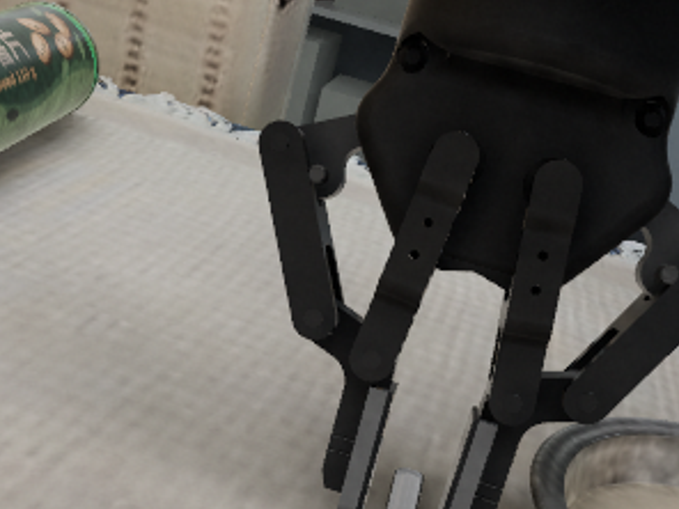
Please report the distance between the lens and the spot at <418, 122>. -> The spot at <418, 122> is at a depth of 26.2 centimetres.
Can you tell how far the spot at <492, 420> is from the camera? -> The distance between the lens and the spot at <492, 420> is 26.4 centimetres.
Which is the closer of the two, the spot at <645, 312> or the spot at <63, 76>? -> Between the spot at <645, 312> and the spot at <63, 76>, the one closer to the camera is the spot at <645, 312>.
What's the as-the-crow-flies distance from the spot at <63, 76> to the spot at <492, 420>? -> The spot at <63, 76> and the spot at <492, 420> are 36.7 centimetres apart.
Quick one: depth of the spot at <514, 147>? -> In camera coordinates, the spot at <514, 147> has a depth of 25.9 centimetres.
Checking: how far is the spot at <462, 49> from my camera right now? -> The spot at <462, 49> sits 24.6 centimetres from the camera.
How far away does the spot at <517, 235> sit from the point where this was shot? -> The spot at <517, 235> sits 25.9 centimetres from the camera.
